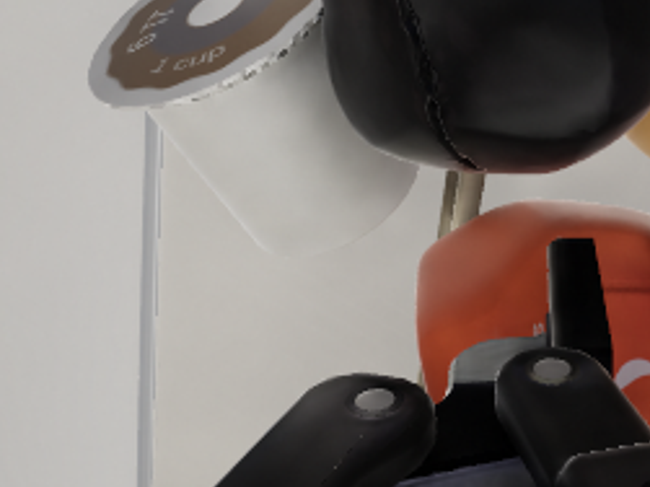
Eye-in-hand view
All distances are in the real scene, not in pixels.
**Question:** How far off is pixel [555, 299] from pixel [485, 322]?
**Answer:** 6.4 centimetres.

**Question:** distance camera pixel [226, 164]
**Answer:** 20.1 centimetres.

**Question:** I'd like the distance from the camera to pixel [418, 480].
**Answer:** 11.5 centimetres.

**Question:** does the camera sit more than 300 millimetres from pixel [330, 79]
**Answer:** No.

